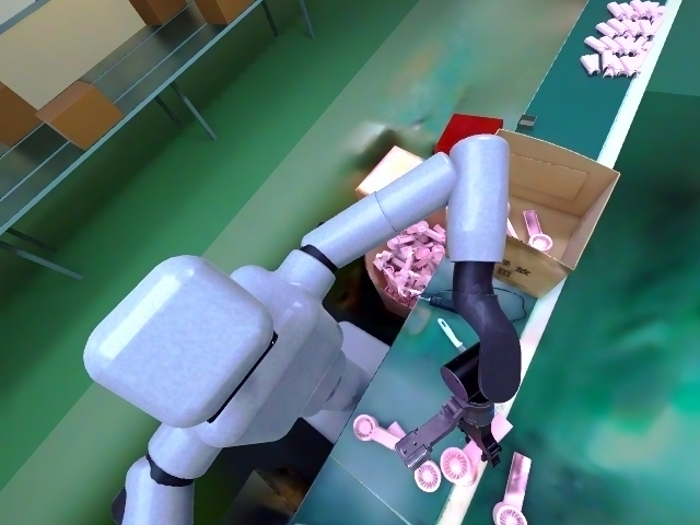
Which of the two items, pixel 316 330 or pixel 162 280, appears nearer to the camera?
pixel 162 280

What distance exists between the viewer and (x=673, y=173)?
949 mm

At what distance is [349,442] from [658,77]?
1724mm

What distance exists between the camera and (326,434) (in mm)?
1275

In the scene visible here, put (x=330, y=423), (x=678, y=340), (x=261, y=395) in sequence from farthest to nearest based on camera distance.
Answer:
1. (x=330, y=423)
2. (x=678, y=340)
3. (x=261, y=395)

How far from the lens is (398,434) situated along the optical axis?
2.554ft

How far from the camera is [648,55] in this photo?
47.05 inches

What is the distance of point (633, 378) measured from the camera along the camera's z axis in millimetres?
735

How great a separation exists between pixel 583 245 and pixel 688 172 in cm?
61.1

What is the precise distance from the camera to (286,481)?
1.316 meters

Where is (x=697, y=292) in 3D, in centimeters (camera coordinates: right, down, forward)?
(92.1, 8.0, 78.5)

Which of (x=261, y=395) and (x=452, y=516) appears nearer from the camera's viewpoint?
(x=261, y=395)

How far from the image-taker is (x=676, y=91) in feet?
3.566

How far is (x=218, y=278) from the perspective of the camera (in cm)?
30.8

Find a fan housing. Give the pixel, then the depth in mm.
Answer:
[465,471], 588 mm

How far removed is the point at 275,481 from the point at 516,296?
47.94 inches

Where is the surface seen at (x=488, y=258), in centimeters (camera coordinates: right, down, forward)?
(20.1, -0.6, 43.0)

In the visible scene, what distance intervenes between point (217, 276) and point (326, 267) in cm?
23.8
